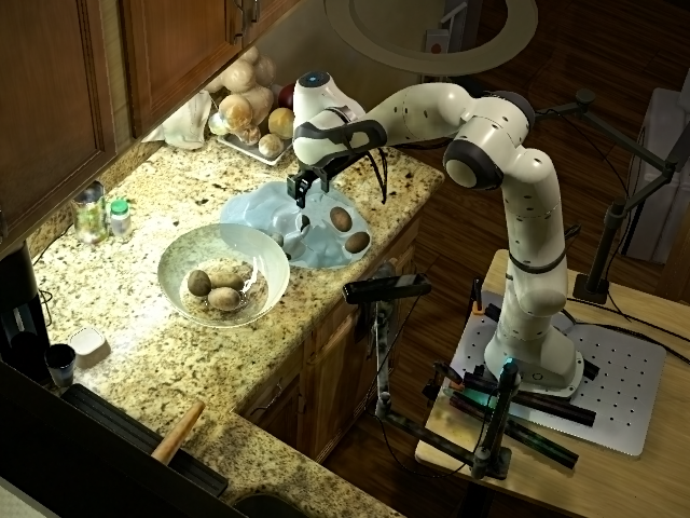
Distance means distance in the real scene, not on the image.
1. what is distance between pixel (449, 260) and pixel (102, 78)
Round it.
2.1 m
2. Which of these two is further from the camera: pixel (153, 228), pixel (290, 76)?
Pixel (290, 76), I'd say.
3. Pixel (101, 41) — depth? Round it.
Its depth is about 2.1 m.
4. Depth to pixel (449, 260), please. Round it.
Its depth is about 4.1 m.
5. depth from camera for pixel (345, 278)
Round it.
About 2.8 m from the camera.
